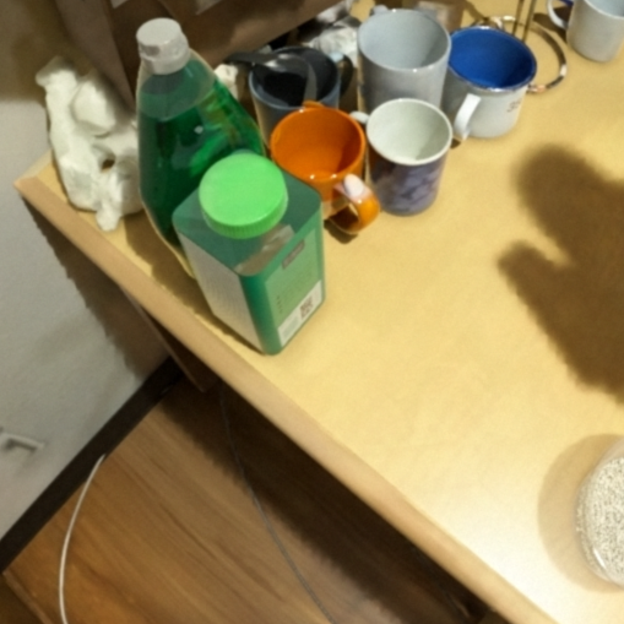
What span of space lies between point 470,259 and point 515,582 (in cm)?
30.6

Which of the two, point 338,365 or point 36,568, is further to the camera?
point 36,568

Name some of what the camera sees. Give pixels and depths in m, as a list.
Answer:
- purple patterned mug (394, 128): 0.605 m

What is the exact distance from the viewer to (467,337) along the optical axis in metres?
0.575

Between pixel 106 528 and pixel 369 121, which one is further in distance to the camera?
pixel 106 528

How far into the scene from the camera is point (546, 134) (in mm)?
666

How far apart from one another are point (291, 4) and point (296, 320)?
0.318 m

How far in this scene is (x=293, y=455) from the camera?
131.3 cm

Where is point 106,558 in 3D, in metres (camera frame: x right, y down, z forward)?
(-0.443, 0.523, 1.239)

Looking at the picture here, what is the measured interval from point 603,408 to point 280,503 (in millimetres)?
864

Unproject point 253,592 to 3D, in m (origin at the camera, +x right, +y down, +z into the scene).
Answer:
(-0.120, 0.570, 1.201)

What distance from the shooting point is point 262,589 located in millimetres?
1204

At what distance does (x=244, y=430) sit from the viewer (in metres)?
1.339

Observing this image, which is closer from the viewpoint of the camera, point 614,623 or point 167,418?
point 614,623

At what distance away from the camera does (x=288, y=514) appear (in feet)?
4.145

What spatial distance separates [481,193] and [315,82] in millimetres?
204

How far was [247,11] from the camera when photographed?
55.2 cm

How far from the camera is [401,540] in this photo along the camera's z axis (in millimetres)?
1230
